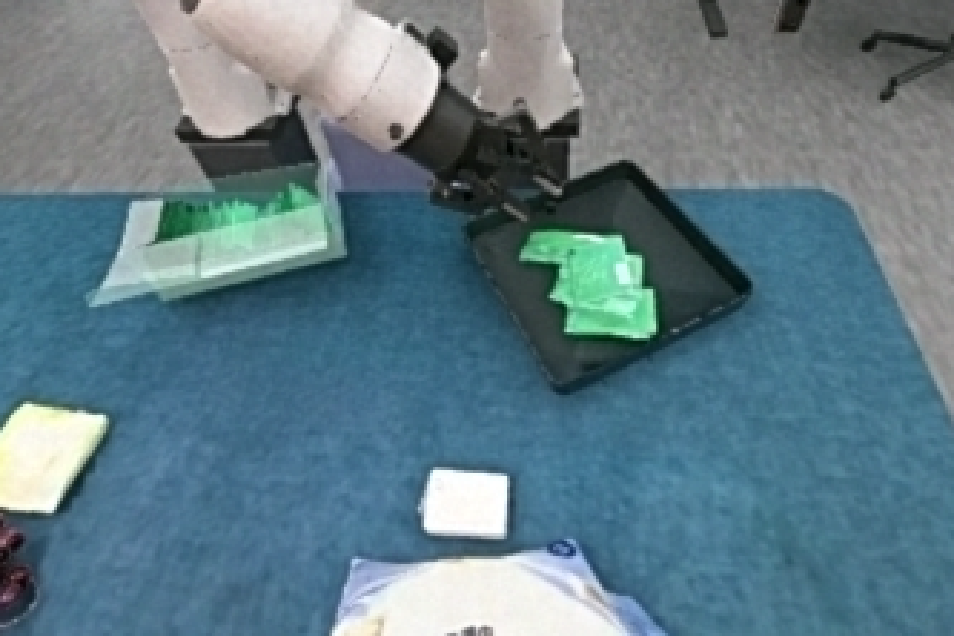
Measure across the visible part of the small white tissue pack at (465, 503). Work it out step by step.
Actual span ≈ 8.0 cm
Edges: (421, 501), (506, 506)
Span in pixels = √((506 − 421)² + (506 − 501)²) = 85 px
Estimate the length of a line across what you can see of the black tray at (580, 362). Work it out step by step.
Actual span ≈ 27.1 cm
Edges: (507, 313), (692, 220)
Span in pixels = √((692 − 507)² + (313 − 220)²) = 207 px
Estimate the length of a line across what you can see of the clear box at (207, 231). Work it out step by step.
Actual span ≈ 13.9 cm
Edges: (195, 183), (221, 286)
Span in pixels = √((221 − 195)² + (286 − 183)²) = 106 px
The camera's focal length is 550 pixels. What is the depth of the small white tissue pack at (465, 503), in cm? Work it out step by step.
Depth = focal length × actual span ÷ span in pixels = 550 × 8.0 ÷ 85 = 51.8 cm
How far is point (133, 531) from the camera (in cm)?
53.9
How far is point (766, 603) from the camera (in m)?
0.47
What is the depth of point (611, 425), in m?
0.58
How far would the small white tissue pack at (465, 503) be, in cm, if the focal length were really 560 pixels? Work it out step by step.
Depth = focal length × actual span ÷ span in pixels = 560 × 8.0 ÷ 85 = 52.7 cm
